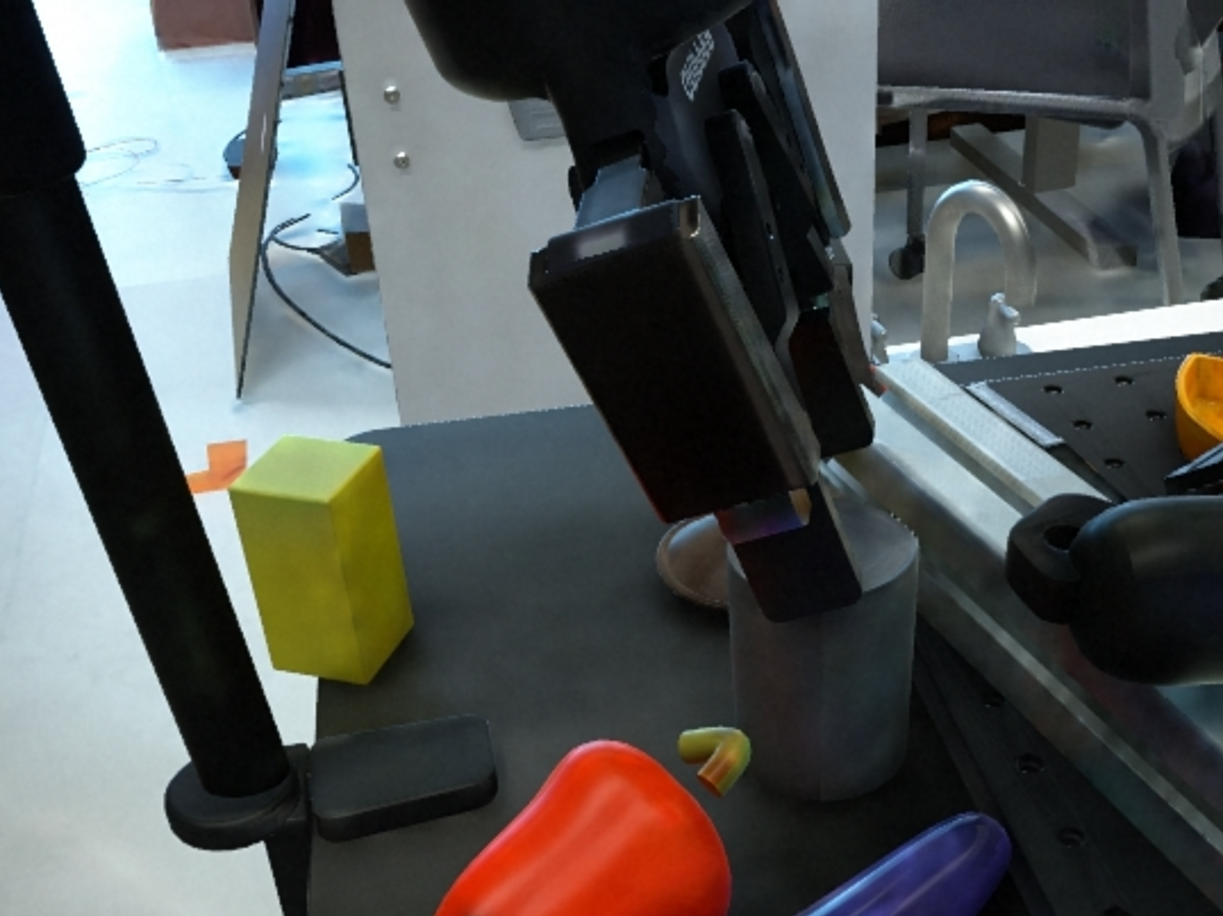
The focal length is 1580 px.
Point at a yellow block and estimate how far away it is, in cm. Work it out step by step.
Location: (342, 501)
Edges: (298, 436), (344, 681)
Size in pixels = sqrt((344 - 298)^2 + (681 - 436)^2) = 249 px
True size ≈ 6.7 cm
Depth = focal length * true size / size in pixels = 1580 * 6.7 / 249 = 42.5 cm
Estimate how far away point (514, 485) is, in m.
0.519
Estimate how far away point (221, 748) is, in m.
0.367
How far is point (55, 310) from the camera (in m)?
0.308
